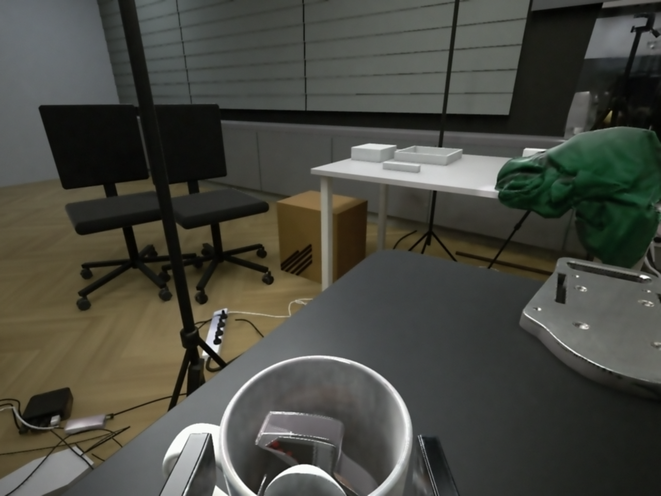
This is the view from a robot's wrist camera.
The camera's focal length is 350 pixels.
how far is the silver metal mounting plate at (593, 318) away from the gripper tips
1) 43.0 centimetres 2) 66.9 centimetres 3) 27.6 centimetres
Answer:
1
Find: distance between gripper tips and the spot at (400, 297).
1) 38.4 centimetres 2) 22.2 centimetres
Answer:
1
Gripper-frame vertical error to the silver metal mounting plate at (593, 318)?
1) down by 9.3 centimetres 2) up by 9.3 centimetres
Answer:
1
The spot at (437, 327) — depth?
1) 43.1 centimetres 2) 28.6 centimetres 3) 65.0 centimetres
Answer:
1
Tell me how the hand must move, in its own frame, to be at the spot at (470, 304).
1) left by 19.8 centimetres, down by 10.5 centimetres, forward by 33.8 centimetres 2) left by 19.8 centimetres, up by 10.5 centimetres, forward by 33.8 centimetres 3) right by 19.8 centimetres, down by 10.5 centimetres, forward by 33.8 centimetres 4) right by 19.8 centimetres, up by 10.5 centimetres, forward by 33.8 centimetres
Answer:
3
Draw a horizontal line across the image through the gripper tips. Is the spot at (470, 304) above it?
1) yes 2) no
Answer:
1
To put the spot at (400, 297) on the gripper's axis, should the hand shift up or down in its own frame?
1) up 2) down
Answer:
2
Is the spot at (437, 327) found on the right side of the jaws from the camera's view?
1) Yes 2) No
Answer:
1
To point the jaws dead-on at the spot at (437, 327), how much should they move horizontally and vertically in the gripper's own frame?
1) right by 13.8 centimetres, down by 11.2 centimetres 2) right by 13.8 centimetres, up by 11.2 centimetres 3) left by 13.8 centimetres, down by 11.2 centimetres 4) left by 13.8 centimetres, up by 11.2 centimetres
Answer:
1
